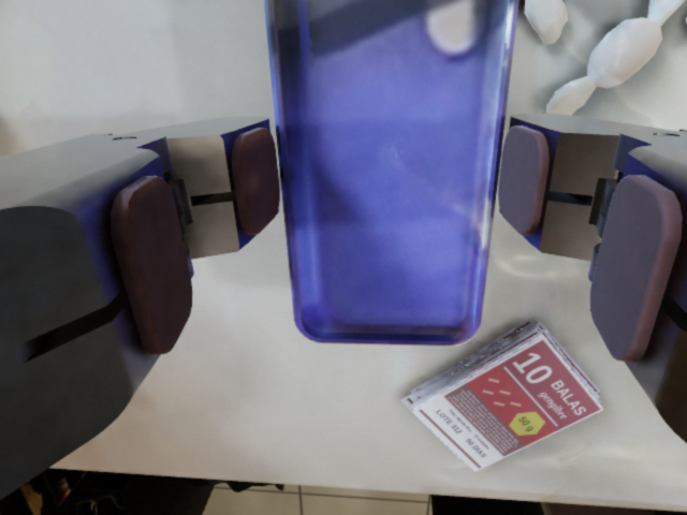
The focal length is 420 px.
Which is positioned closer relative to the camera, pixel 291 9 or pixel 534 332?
pixel 291 9

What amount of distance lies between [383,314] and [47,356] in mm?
137

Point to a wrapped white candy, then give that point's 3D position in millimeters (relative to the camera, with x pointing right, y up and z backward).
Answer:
(637, 48), at (122, 86, -167)

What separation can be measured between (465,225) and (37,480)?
41.07 inches

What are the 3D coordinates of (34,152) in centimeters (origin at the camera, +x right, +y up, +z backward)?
(-5.9, 2.0, -8.4)

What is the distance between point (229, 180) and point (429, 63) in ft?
0.26

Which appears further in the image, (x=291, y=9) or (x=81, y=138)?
(x=291, y=9)

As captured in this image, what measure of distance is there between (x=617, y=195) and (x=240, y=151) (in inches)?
3.56

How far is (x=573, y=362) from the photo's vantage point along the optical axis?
0.24 m

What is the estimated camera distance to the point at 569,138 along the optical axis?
10.2 cm

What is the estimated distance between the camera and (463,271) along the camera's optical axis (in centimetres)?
17.0

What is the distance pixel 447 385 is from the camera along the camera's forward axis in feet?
0.82

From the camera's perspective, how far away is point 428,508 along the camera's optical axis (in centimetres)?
150.7

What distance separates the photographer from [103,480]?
0.85 meters

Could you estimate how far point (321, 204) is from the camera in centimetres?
16.5

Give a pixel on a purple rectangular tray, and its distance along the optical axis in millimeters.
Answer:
(427,75), 142 millimeters

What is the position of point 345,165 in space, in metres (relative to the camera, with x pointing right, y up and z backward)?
(0.001, 0.034, -0.158)

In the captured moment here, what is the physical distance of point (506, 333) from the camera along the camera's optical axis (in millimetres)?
246

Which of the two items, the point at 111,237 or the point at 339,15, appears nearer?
the point at 111,237

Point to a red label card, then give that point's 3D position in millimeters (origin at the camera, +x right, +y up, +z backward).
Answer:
[486,420], at (88, -100, -253)
